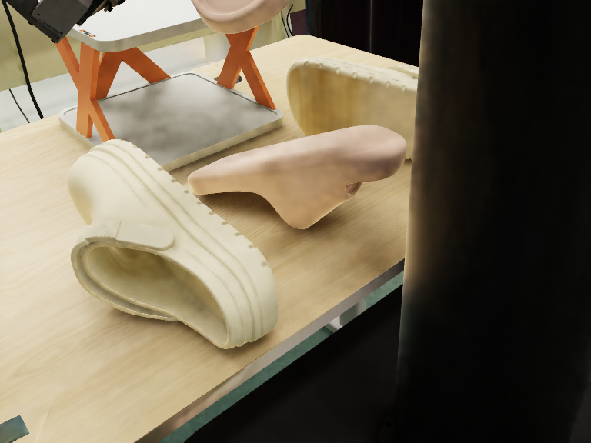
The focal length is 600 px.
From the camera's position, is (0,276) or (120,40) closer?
(0,276)

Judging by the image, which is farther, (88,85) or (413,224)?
(88,85)

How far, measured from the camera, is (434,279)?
1.459 feet

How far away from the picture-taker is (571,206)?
1.182 feet

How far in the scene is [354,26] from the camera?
7.943ft

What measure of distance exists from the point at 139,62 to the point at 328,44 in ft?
1.21

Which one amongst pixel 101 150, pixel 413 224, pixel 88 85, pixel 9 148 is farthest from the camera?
pixel 9 148

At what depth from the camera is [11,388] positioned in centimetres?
47.1

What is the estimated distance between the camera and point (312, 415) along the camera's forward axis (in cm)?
72.2

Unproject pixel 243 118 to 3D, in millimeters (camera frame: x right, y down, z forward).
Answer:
(-73, -144, 835)

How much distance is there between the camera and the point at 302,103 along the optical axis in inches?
29.92

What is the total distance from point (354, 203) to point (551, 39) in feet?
1.22

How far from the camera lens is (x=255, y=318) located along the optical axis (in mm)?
452

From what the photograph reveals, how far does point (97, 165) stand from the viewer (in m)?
0.54

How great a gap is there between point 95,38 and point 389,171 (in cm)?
35.1

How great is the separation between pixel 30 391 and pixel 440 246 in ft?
1.10

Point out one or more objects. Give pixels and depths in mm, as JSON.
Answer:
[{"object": "slipper", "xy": [303, 165], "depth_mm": 558}, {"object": "cream clog", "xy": [138, 215], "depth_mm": 497}]

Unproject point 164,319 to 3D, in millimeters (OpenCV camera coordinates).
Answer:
(-114, 85, 516)
